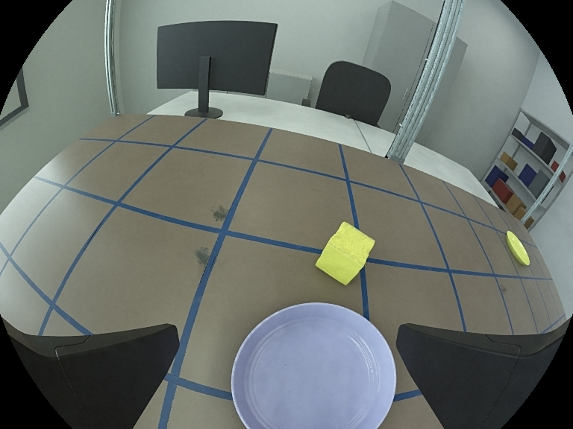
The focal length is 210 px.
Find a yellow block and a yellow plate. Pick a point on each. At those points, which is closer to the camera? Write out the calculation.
Yellow block: pixel (351, 253), depth ≈ 27.4 cm
Yellow plate: pixel (515, 244), depth ≈ 51.8 cm
Compare the depths: 27.4 < 51.8
Answer: yellow block
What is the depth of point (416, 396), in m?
0.177
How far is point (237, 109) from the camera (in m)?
1.026
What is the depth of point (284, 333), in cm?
23.5
